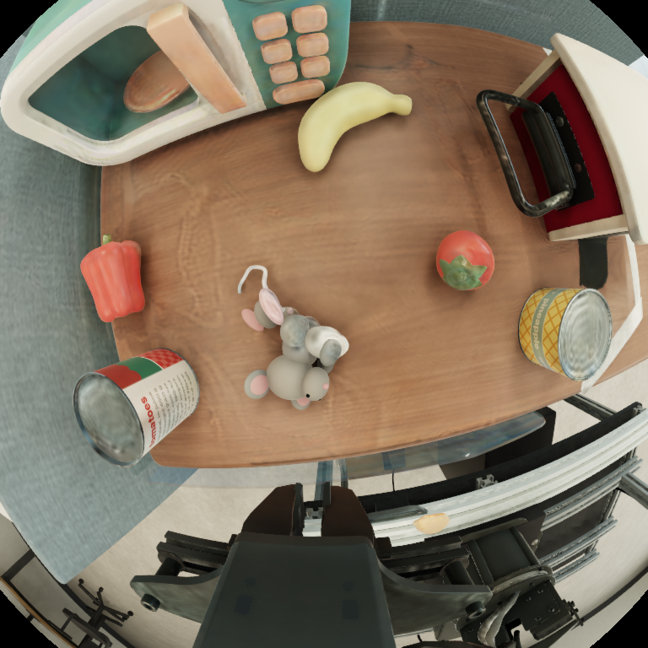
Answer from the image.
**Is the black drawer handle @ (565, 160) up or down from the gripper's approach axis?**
up

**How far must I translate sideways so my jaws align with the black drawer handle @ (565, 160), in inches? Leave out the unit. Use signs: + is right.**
+6.9

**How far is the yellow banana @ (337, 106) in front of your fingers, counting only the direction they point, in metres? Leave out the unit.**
0.051

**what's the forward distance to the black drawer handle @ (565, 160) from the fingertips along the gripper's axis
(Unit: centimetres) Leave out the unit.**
2.5

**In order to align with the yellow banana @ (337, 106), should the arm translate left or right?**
right

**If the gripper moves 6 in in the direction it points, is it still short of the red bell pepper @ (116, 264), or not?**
No

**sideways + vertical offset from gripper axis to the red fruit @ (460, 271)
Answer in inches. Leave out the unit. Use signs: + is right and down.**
+3.4, -4.2

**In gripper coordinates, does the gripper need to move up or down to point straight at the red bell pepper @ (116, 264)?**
up

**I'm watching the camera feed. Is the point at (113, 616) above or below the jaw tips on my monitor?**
Below

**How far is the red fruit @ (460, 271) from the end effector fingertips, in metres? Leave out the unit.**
0.148

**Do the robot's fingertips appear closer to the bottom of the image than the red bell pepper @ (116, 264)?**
Yes

